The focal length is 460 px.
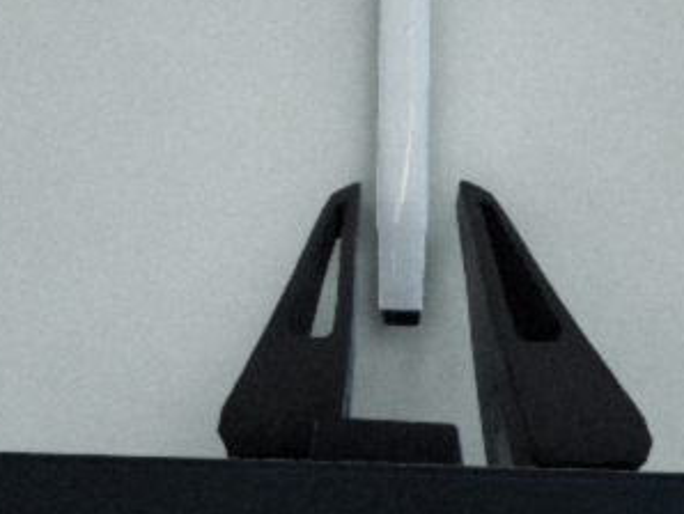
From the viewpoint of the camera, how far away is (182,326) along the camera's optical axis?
6.15 inches

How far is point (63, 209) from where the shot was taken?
6.31 inches

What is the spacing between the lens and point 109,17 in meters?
0.158

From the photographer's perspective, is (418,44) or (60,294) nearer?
(418,44)

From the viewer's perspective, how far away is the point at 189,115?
0.509 feet

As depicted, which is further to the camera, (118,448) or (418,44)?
(118,448)

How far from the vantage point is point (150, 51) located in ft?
0.513

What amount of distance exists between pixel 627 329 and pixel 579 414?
9.4 centimetres

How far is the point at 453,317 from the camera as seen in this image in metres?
0.146

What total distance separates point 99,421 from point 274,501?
135mm

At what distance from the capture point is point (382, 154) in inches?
5.24

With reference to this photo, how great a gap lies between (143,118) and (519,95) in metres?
0.128

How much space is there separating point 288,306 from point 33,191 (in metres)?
0.128

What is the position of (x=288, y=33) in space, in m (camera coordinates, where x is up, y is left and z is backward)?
(0.078, 0.018, -0.151)

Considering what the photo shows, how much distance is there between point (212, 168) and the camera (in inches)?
6.08

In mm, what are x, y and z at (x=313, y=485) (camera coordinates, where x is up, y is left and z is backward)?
(-22, 3, -49)
